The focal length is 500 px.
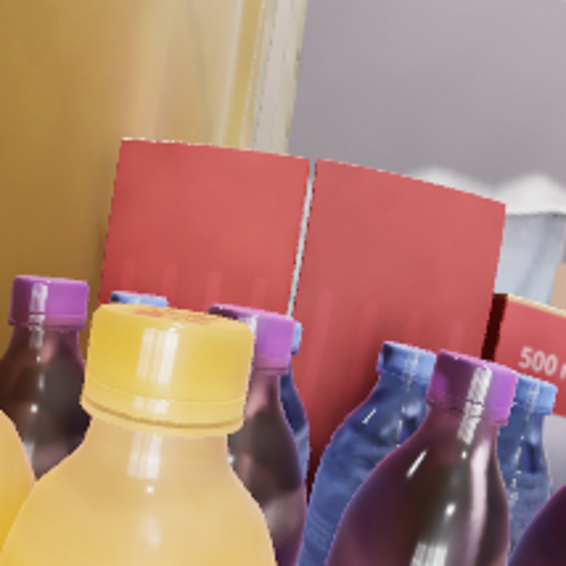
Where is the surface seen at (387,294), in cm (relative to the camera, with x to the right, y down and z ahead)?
(6.3, 0.5, 30.2)

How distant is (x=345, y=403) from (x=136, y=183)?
19.0cm

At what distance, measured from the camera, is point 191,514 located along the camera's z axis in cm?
7.7

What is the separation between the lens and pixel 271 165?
31.0 cm

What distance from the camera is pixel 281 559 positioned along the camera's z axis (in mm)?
151

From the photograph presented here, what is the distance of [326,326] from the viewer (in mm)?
304

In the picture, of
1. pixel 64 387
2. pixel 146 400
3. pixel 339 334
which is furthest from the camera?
pixel 339 334

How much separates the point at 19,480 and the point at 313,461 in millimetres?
226

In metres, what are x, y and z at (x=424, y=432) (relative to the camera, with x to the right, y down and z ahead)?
(0.050, 0.049, 0.165)

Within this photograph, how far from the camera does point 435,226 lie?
0.988 feet

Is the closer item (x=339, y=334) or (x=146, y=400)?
(x=146, y=400)

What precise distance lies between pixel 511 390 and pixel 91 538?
0.139 meters

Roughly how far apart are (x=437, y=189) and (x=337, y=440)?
16.3 cm

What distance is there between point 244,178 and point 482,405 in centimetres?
20.7

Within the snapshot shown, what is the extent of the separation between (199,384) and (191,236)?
0.241 meters

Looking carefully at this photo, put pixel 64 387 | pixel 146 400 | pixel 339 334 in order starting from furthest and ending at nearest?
pixel 339 334, pixel 64 387, pixel 146 400

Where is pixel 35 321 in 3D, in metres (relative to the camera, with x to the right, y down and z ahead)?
(-0.089, 0.011, 0.167)

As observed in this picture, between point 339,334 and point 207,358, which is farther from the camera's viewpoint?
point 339,334

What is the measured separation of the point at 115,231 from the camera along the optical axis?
12.30 inches

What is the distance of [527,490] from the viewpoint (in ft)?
0.730

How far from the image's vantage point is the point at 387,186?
0.994 ft

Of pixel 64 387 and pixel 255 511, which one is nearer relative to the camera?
pixel 255 511

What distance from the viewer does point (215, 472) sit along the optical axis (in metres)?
0.085
